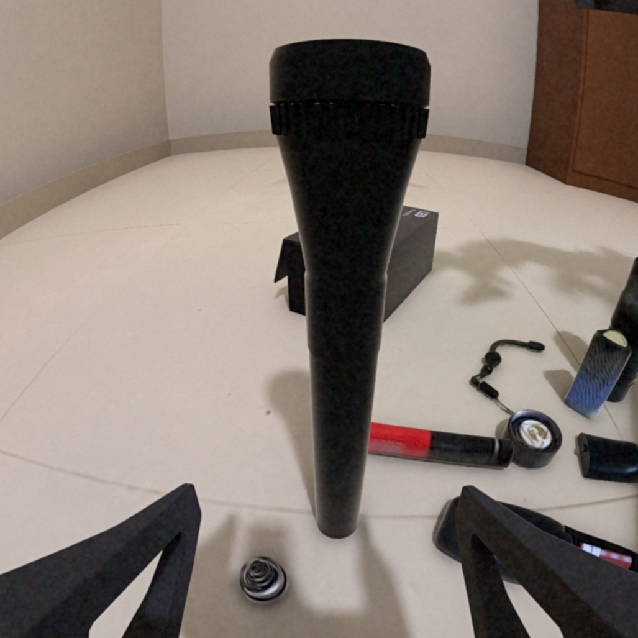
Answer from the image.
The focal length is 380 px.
The surface at [578, 77] or the small tail cap @ [263, 578]: which one is farther away from the camera?
=> surface at [578, 77]
How far away from the viewer does the surface at [122, 94] sit, in cm? Round it. Digits only.
=> 144
Say the depth of the black round cap @ [526, 435]. Answer in cm. Round it. Digits only.
=> 25
I'd like the distance from the camera to the long black flashlight @ [365, 158]. Answer in cm. Round it. Digits only.
=> 9
Distance of the surface at [363, 296] from the lens, in cm? Round it. Digits only.
=> 12
What depth would a depth sensor at the camera report for the surface at [387, 319], in cm? Round it. Digits only.
=> 43
Determine whether the surface at [122, 127] is located at a distance greater than 100 cm from the camera. (yes/no)
=> Yes
depth from camera for the surface at [25, 40]
Answer in cm. Round it. Digits only.
=> 78
